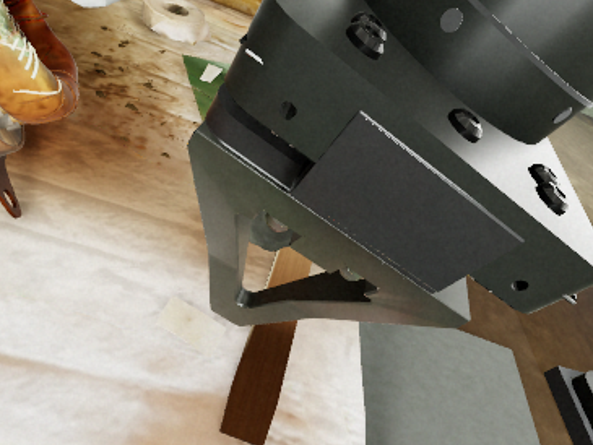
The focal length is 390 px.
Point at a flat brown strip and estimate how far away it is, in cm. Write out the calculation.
Location: (262, 361)
Endpoints: (237, 370), (282, 385)
Size in the image = sqrt((282 - 237)^2 + (385 - 370)^2) = 47 px
Physical size ≈ 2.2 cm
Depth = focal length * physical size / size in the image = 390 * 2.2 / 47 = 18.3 cm
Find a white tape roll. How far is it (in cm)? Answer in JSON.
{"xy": [181, 20], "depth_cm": 35.8}
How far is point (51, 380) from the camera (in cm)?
15.2
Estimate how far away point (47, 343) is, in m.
0.160
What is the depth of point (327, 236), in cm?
7.7
